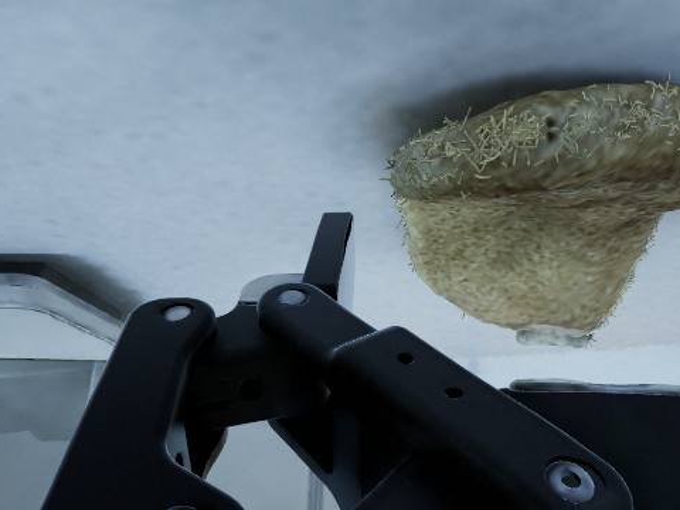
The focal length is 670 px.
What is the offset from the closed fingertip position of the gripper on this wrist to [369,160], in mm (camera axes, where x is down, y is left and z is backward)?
(-19, 39, -8)

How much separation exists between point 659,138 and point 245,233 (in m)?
0.140

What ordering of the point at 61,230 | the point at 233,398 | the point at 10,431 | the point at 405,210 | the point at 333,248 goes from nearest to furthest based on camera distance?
the point at 233,398 < the point at 333,248 < the point at 405,210 < the point at 61,230 < the point at 10,431

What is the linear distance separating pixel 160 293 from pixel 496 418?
245 mm

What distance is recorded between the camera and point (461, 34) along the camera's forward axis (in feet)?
0.414

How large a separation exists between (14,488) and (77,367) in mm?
68

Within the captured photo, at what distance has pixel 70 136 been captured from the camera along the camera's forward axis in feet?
0.564

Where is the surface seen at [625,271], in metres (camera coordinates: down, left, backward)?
(0.005, -0.086, -0.199)

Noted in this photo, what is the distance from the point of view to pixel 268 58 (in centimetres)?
13.7

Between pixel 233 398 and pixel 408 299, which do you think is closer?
pixel 233 398

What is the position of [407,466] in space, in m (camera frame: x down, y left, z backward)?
(0.027, -0.008, -0.084)

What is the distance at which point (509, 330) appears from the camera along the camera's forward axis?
332 millimetres

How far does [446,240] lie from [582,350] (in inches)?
8.18

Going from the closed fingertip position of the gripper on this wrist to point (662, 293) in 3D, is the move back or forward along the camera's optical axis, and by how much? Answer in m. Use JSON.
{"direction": "forward", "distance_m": 0.098}

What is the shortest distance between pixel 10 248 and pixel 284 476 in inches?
10.09

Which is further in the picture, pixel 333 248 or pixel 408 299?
pixel 408 299

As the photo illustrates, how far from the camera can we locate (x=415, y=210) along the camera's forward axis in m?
0.184

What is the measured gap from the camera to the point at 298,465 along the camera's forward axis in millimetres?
459

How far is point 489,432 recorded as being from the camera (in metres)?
0.077

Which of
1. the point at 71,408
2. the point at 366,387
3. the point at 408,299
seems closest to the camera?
the point at 366,387

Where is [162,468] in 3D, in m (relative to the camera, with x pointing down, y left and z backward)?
(0.025, 0.021, -0.079)

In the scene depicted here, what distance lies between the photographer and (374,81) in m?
0.142

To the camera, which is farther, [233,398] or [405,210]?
[405,210]

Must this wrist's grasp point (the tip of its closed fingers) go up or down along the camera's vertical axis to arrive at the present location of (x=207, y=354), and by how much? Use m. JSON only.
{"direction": "down", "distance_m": 0.022}

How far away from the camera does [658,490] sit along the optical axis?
0.078 meters

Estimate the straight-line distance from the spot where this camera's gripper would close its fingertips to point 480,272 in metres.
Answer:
0.036

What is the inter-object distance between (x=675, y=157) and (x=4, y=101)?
14.6 centimetres
